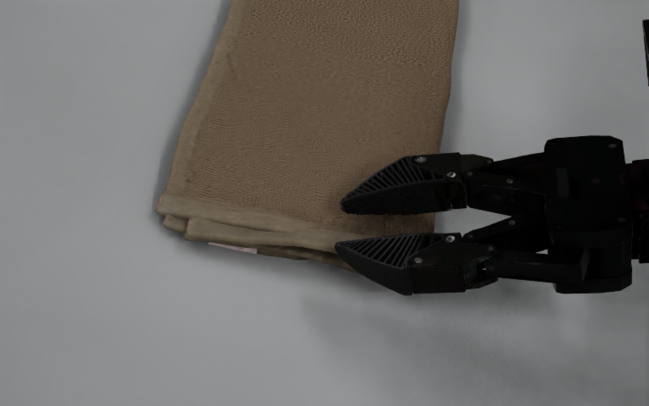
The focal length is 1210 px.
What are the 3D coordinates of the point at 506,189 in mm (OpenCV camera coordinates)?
(110, -8, 730)

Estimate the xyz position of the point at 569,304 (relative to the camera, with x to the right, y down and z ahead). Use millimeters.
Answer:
(157, 65, 770)

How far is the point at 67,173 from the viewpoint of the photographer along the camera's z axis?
2.545 ft

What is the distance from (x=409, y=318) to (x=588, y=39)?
0.353m

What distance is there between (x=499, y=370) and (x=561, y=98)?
0.276m

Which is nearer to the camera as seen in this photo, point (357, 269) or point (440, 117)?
point (357, 269)

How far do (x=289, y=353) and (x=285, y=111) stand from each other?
191 mm

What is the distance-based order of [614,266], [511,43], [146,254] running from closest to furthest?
[614,266] < [146,254] < [511,43]

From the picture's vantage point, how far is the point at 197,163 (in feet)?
2.556

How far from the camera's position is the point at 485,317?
0.751m

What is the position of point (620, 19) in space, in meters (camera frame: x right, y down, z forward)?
(0.247, -0.153, 1.007)

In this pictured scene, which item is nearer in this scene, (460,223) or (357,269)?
(357,269)

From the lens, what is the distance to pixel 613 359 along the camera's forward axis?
74.4 cm

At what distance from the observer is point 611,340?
2.478 ft

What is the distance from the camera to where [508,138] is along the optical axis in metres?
0.875

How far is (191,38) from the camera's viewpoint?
893mm

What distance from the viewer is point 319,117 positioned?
2.708ft

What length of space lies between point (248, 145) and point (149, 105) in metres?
0.086

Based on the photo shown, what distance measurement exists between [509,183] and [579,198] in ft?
0.165

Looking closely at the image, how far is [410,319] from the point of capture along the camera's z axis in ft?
2.426

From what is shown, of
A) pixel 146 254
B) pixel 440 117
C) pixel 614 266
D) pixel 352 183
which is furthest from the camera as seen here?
pixel 440 117

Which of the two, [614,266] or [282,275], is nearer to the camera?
[614,266]

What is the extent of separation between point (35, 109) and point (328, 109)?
0.198 metres
